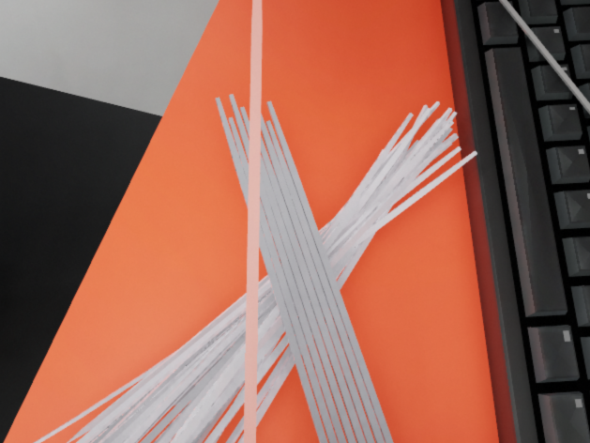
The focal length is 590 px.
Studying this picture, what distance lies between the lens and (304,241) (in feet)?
0.654

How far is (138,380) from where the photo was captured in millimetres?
209

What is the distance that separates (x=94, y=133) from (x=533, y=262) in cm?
66.9

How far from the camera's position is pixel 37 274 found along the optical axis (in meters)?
0.707

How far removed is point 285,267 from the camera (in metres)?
0.196

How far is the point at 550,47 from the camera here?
9.62 inches

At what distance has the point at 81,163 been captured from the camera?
756mm

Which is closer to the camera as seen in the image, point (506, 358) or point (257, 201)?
point (257, 201)

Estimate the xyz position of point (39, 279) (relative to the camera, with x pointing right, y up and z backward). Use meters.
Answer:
(-0.305, -0.069, -0.705)

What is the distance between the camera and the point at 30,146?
758 millimetres

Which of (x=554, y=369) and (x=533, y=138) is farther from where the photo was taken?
(x=533, y=138)

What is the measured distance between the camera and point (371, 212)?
222 millimetres

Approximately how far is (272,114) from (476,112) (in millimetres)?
89

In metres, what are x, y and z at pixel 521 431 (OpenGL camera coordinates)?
(0.078, -0.072, -0.201)

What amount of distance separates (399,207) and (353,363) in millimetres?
60

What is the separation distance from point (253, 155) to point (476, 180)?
0.143m

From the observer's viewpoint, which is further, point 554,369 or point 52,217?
point 52,217

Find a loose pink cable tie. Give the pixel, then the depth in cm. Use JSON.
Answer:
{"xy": [253, 264], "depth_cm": 11.0}
